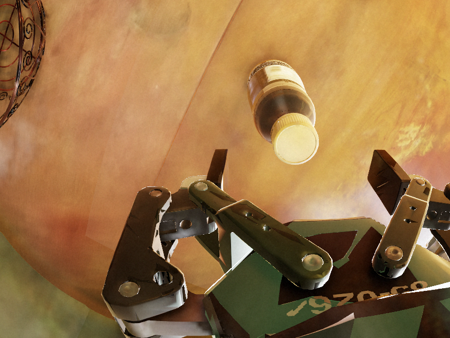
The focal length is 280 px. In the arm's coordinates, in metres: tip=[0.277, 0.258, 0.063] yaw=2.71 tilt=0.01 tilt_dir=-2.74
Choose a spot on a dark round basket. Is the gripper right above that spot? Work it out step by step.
Dark round basket: pixel (1, 122)
Going straight down, the gripper lands at: (293, 142)
Gap right in the image: about -0.366 m
Gap up in the image: about -0.019 m (as if seen from straight overhead; perspective puts the point's pixel above the landing spot)
Image right, in the arm's axes = (cos(yaw), sin(yaw)) = (cos(2.71), sin(2.71)) = (-0.908, 0.418)
Image up, in the arm's axes = (-sin(yaw), cos(yaw)) = (-0.418, -0.908)
Move = gap right * image right + gap up * image up = -0.366 * (-0.908, 0.418) + (-0.019) * (-0.418, -0.908) = (0.340, -0.136) m
New position = tip + move = (0.277, 0.258) + (0.340, -0.136) = (0.617, 0.122) m
Distance to move = sqrt(0.340^2 + (-0.136)^2) = 0.366 m
Lined up (within 0.02 m)? 0.366 >= 0.02, so no
